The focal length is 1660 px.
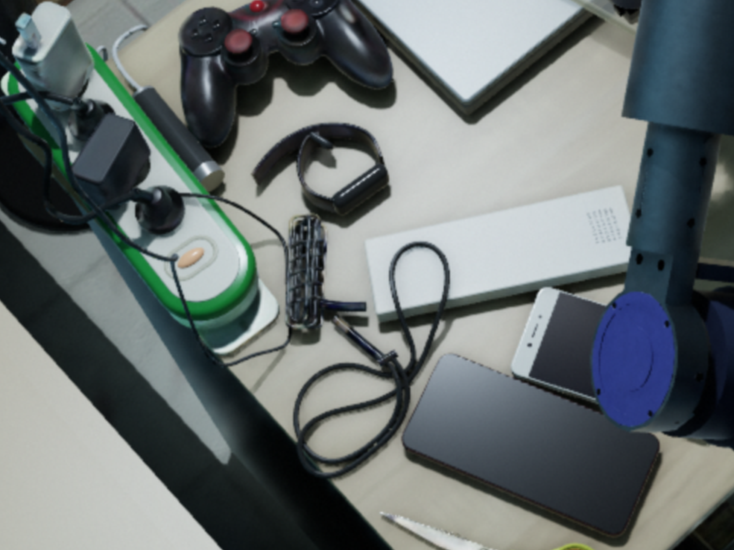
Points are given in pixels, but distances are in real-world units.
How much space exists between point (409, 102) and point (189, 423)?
0.818 m

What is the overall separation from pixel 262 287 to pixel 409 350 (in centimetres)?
11.5

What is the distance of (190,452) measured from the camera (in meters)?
1.930

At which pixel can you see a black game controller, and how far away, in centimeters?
(216, 53), 121.6 centimeters

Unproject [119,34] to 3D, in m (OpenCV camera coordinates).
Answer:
(-0.324, -0.315, 2.180)

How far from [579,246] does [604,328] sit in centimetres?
27.5

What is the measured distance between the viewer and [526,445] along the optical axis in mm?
1094

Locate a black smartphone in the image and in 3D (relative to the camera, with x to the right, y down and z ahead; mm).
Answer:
[566, 453], at (131, 118, 1089)

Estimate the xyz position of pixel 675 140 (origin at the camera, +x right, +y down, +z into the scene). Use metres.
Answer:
(0.153, -0.067, 0.820)

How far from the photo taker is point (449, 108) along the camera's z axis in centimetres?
121.7

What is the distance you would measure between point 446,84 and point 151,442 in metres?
0.867

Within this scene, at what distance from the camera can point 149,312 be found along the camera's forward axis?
4.902ft

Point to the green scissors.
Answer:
(442, 540)

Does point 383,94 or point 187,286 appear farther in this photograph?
point 383,94

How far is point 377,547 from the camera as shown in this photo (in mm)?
1273

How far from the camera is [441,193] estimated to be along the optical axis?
118.9cm

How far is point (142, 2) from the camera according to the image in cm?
219.6

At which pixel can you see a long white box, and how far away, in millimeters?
[549, 227], 1151 millimeters

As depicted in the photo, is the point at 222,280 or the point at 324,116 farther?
the point at 324,116

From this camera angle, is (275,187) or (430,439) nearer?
(430,439)

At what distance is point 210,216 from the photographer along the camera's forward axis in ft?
3.818
